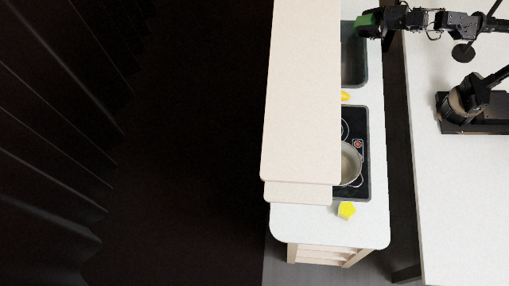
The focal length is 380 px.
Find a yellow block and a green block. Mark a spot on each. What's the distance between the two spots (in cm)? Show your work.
Yellow block: pixel (349, 208), depth: about 91.5 cm
Green block: pixel (363, 21), depth: about 85.5 cm
Difference across the image: about 42.7 cm
Depth difference = 91.5 - 85.5 = 6.0 cm
Straight-line distance = sqrt(difference across the image^2 + depth difference^2) = sqrt(42.7^2 + 6.0^2) = 43.1 cm
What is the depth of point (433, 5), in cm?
133.5
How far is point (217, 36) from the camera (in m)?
1.890
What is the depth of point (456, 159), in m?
1.105
